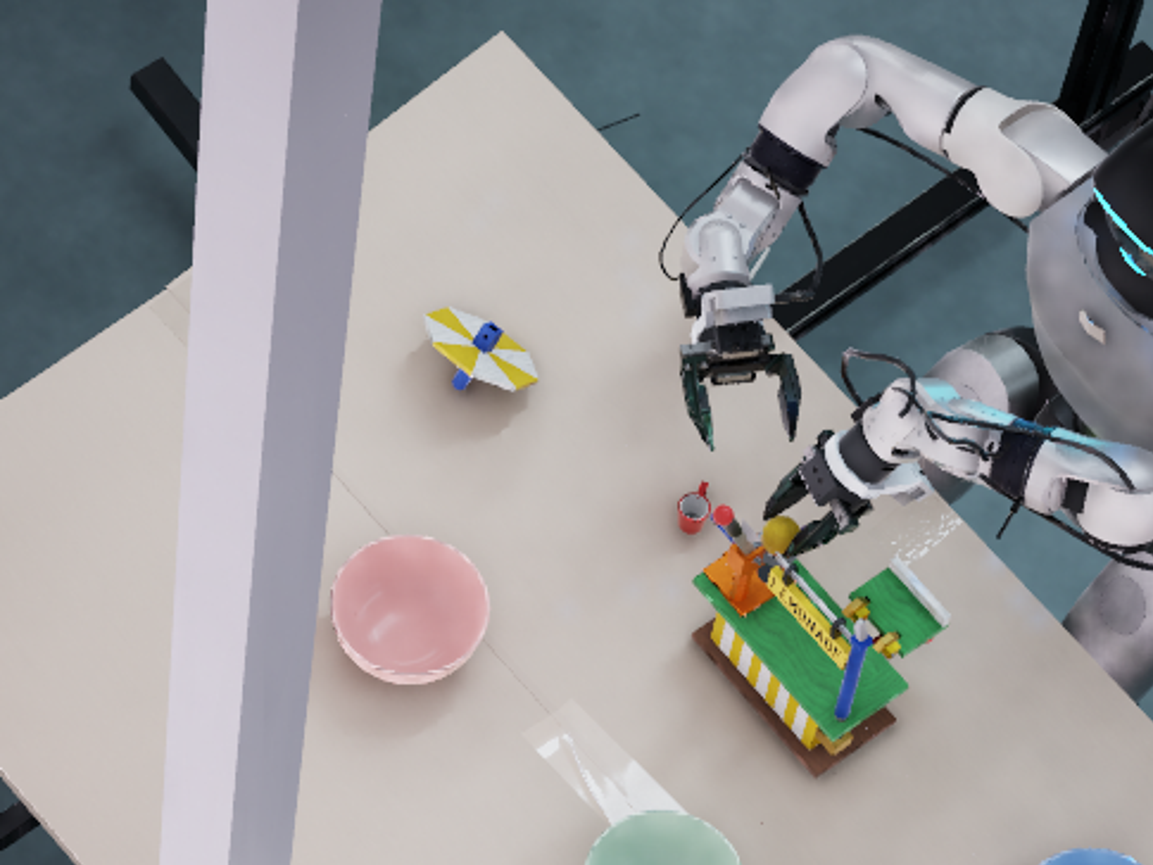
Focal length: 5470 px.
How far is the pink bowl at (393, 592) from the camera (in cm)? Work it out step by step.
True size ≈ 13.0 cm
Edge pixels: (331, 609), (489, 609)
Size in pixels = 489 - 331 = 158 px
Distance = focal length * true size / size in pixels = 5470 * 13.0 / 158 = 450.1 cm
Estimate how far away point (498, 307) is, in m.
4.705
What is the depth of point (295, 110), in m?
2.558
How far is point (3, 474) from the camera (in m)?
4.572
